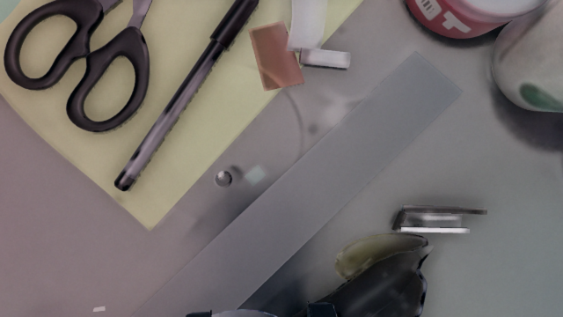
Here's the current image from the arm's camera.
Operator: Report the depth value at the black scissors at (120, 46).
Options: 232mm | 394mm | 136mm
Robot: 232mm
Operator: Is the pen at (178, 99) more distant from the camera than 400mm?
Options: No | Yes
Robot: No
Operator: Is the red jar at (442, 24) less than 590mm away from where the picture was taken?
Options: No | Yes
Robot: Yes
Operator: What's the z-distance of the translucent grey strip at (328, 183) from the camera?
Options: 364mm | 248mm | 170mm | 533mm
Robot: 248mm
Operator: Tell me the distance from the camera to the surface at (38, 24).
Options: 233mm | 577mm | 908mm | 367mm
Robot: 233mm
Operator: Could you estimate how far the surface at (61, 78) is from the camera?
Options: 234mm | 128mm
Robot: 234mm
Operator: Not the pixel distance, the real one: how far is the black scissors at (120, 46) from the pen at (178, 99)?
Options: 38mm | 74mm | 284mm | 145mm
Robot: 38mm
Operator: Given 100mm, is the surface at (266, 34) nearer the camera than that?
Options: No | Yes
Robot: No
